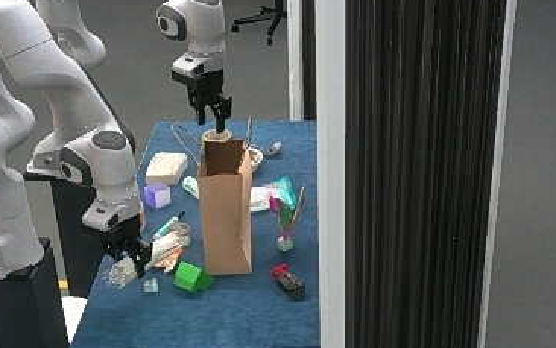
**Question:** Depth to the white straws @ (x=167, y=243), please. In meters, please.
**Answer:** 2.07 m

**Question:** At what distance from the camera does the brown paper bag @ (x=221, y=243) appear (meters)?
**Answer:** 2.10 m

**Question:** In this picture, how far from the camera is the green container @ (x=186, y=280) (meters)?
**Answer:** 2.06 m

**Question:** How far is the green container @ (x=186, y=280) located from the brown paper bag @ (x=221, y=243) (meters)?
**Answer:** 0.12 m

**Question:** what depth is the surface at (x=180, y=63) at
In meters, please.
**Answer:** 2.07 m

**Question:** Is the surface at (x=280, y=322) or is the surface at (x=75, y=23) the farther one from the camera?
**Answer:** the surface at (x=75, y=23)

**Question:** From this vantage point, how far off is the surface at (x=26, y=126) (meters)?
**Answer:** 2.09 m

